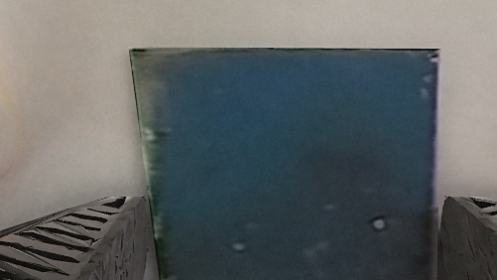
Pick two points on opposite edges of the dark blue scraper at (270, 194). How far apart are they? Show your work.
Actual size ≈ 4.7 cm
Endpoints: (148, 194), (438, 194)
Size in pixels = 438 - 148 = 290 px
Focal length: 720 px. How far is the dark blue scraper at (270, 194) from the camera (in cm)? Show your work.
Distance from the camera = focal length × actual size / size in pixels = 720 × 4.7 / 290 = 11.7 cm
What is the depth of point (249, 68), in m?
0.129
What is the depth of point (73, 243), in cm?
8.7
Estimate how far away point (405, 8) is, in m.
0.138
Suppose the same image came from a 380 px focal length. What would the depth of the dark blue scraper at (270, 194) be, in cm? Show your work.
Distance from the camera = focal length × actual size / size in pixels = 380 × 4.7 / 290 = 6.2 cm
